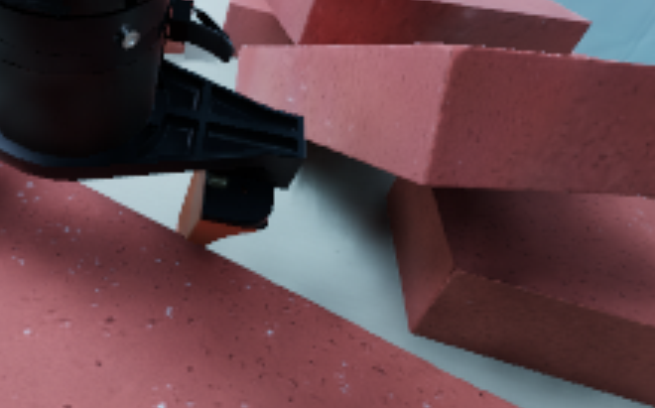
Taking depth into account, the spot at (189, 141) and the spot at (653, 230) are 28.7 centimeters apart.
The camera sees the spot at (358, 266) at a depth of 31.5 centimeters.
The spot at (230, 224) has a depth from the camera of 17.3 centimeters.
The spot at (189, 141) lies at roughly 16.6 centimeters from the camera.
